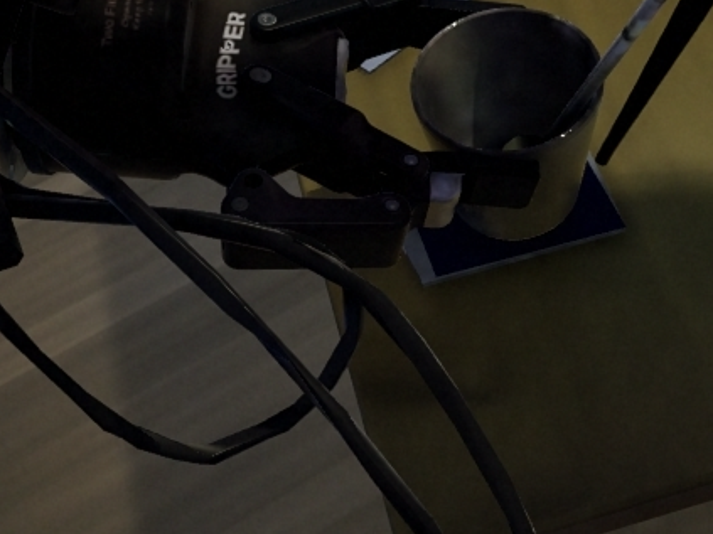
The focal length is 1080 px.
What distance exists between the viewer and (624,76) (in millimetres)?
473

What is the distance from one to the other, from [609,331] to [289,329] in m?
1.025

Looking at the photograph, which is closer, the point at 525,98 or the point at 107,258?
the point at 525,98

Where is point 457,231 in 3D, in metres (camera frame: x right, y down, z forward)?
(0.041, -0.014, 0.440)

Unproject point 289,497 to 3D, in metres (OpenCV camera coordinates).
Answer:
(-0.080, 0.275, 1.297)

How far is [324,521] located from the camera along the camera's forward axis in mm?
1274

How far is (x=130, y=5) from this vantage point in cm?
34.4

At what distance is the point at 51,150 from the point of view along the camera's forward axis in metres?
0.210

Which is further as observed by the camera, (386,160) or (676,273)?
(676,273)

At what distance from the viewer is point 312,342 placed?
1.401 meters

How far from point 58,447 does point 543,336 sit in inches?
42.73

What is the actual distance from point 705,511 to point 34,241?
971 mm

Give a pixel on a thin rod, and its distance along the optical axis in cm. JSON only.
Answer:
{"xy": [627, 39], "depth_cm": 32.2}

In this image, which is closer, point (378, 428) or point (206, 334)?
point (378, 428)

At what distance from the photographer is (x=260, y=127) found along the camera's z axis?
0.358 metres

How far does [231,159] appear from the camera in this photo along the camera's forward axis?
0.353 meters

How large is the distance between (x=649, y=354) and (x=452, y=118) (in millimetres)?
117

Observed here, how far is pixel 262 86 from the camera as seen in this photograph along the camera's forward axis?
0.358m
